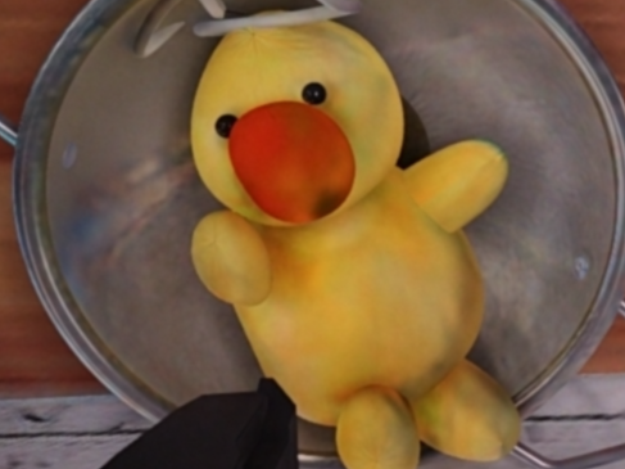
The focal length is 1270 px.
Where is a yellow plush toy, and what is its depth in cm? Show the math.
Position in the image: (359, 288)
Edge pixels: (222, 203), (506, 179)
Size in pixels = √((506 − 222)² + (203 − 179)²) = 285 px
True size ≈ 4.7 cm
Distance from the camera = focal length × true size ÷ size in pixels = 1270 × 4.7 ÷ 285 = 20.9 cm
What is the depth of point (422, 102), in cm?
22.2
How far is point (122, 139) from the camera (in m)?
0.209
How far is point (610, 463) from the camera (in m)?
0.229
